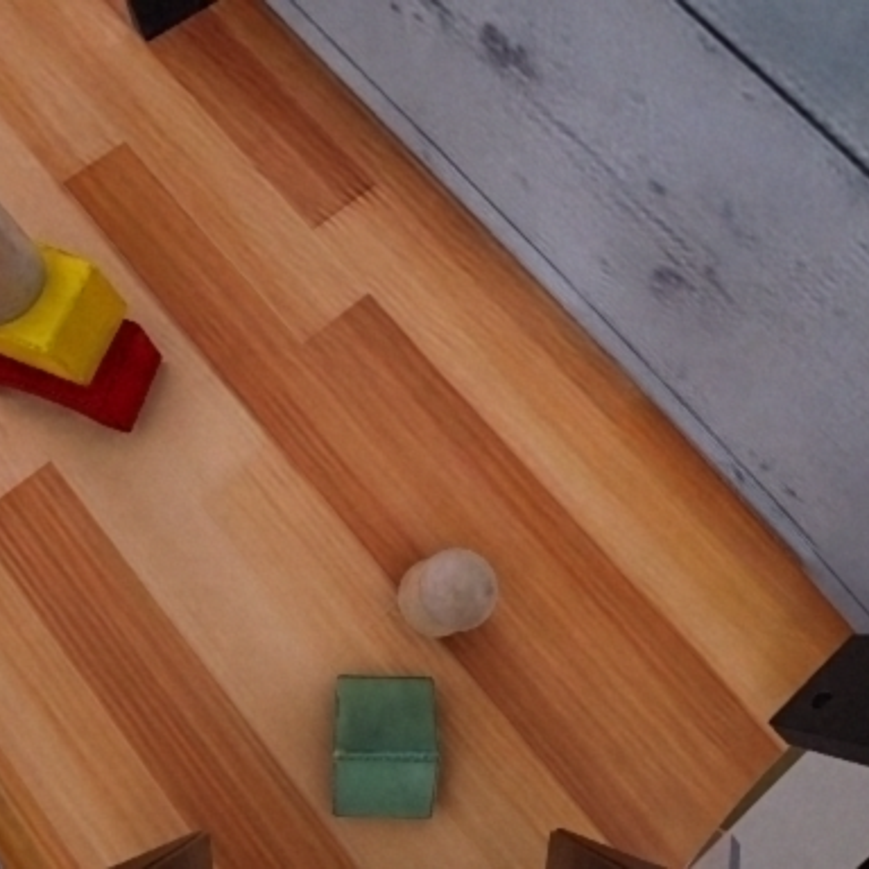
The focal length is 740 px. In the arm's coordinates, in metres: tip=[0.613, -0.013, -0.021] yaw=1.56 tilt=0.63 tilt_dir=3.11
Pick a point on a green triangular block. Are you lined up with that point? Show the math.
Green triangular block: pixel (381, 761)
Going straight down, the gripper lands at: (373, 781)
Gap right in the picture ≈ 0.002 m
Gap up in the picture ≈ 0.006 m
Picture right, in the arm's axes = (cos(yaw), sin(yaw)) = (cos(1.56), sin(1.56)) = (0.011, 1.000)
Picture up, in the arm's axes = (-sin(yaw), cos(yaw)) = (-1.000, 0.011)
Move = gap right × picture right + gap up × picture up = 0.002 × (0.011, 1.000) + 0.006 × (-1.000, 0.011) = (-0.006, 0.002) m
Target = tip + move = (0.613, -0.013) + (-0.006, 0.002) = (0.607, -0.011) m
Distance to move = √((-0.006)² + 0.002²) = 0.006 m
Lined up (within 0.02 m)? 0.006 < 0.02, so yes
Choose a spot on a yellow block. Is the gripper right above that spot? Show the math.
Yellow block: pixel (41, 336)
Going straight down, the gripper lands at: (373, 781)
Gap right in the picture ≈ -0.087 m
Gap up in the picture ≈ 0.115 m
Picture right, in the arm's axes = (cos(yaw), sin(yaw)) = (cos(1.56), sin(1.56)) = (0.011, 1.000)
Picture up, in the arm's axes = (-sin(yaw), cos(yaw)) = (-1.000, 0.011)
Move = gap right × picture right + gap up × picture up = -0.087 × (0.011, 1.000) + 0.115 × (-1.000, 0.011) = (-0.116, -0.086) m
Target = tip + move = (0.613, -0.013) + (-0.116, -0.086) = (0.497, -0.099) m
Distance to move = √((-0.116)² + (-0.086)²) = 0.144 m
Lined up (within 0.02 m)? 0.144 ≥ 0.02, so no
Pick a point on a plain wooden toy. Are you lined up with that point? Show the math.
Plain wooden toy: pixel (455, 591)
Going straight down, the gripper lands at: (373, 781)
Gap right in the picture ≈ 0.019 m
Gap up in the picture ≈ 0.050 m
Picture right, in the arm's axes = (cos(yaw), sin(yaw)) = (cos(1.56), sin(1.56)) = (0.011, 1.000)
Picture up, in the arm's axes = (-sin(yaw), cos(yaw)) = (-1.000, 0.011)
Move = gap right × picture right + gap up × picture up = 0.019 × (0.011, 1.000) + 0.050 × (-1.000, 0.011) = (-0.050, 0.020) m
Target = tip + move = (0.613, -0.013) + (-0.050, 0.020) = (0.563, 0.007) m
Distance to move = √((-0.050)² + 0.020²) = 0.054 m
Lined up (within 0.02 m)? 0.054 ≥ 0.02, so no
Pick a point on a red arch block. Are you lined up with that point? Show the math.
Red arch block: pixel (125, 379)
Going straight down, the gripper lands at: (373, 781)
Gap right in the picture ≈ -0.076 m
Gap up in the picture ≈ 0.116 m
Picture right, in the arm's axes = (cos(yaw), sin(yaw)) = (cos(1.56), sin(1.56)) = (0.011, 1.000)
Picture up, in the arm's axes = (-sin(yaw), cos(yaw)) = (-1.000, 0.011)
Move = gap right × picture right + gap up × picture up = -0.076 × (0.011, 1.000) + 0.116 × (-1.000, 0.011) = (-0.117, -0.075) m
Target = tip + move = (0.613, -0.013) + (-0.117, -0.075) = (0.496, -0.088) m
Distance to move = √((-0.117)² + (-0.075)²) = 0.139 m
Lined up (within 0.02 m)? 0.139 ≥ 0.02, so no
